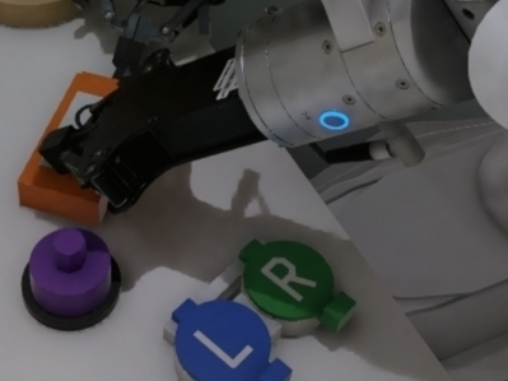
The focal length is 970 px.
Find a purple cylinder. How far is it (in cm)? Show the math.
Location: (70, 277)
Opposite edges: (70, 228), (70, 316)
Apparent size = 316 - 228 = 88 px
Real size ≈ 4.2 cm
Depth = focal length * real size / apparent size = 970 * 4.2 / 88 = 46.3 cm
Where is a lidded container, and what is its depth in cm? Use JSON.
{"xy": [234, 361], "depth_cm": 43.6}
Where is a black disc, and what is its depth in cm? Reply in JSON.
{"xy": [36, 312], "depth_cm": 45.7}
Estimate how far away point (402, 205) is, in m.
1.10
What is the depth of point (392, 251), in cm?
105.5
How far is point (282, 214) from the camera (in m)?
0.52
